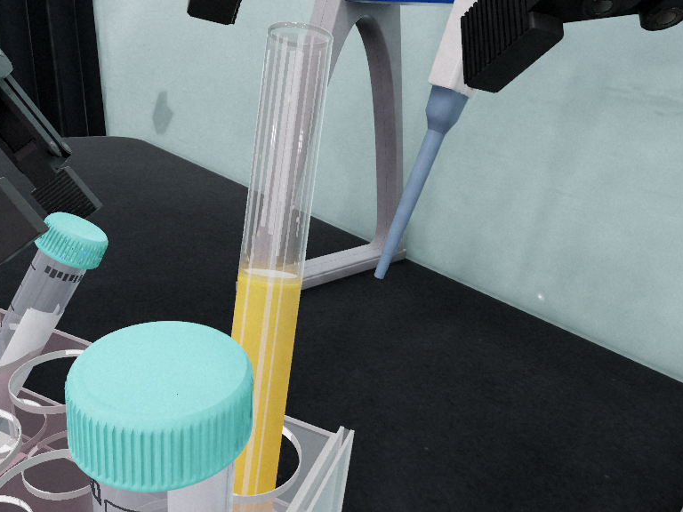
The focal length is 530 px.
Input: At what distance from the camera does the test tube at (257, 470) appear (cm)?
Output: It's 14.5 cm away.
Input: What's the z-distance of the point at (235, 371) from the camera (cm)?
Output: 9.7 cm, roughly.
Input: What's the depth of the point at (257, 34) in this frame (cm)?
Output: It's 58.4 cm away.
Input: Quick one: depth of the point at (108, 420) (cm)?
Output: 8.1 cm or so.
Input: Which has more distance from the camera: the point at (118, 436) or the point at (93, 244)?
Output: The point at (93, 244), by depth.
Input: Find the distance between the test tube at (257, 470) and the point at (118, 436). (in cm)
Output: They're about 7.2 cm apart.
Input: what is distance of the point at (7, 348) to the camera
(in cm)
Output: That's 17.1 cm.
